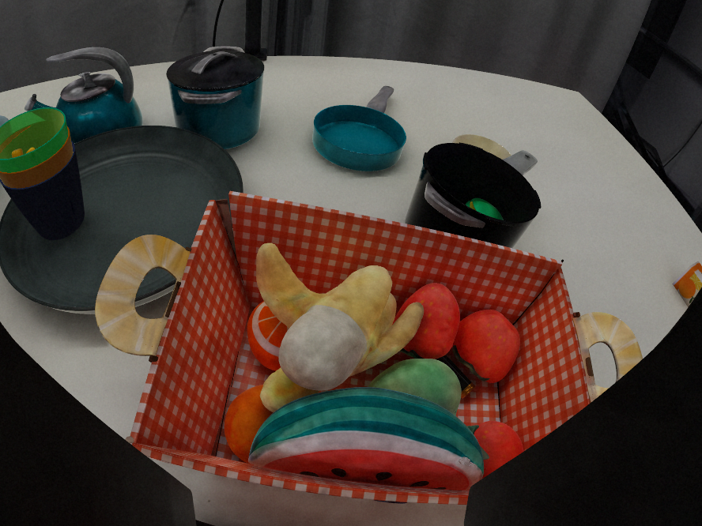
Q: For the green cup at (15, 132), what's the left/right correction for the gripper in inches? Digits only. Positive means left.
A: +11.0
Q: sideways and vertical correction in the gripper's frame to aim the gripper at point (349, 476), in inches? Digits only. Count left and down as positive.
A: [-0.6, +2.1]
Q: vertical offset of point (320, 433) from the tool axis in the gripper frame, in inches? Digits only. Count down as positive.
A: +1.0
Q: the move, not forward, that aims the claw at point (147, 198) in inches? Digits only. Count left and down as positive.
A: [+6.9, -4.9]
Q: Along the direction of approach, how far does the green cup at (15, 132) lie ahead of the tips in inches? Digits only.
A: 8.9
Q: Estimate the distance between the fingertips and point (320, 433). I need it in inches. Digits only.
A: 4.4
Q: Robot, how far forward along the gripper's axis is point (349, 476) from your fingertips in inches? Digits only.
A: 4.6
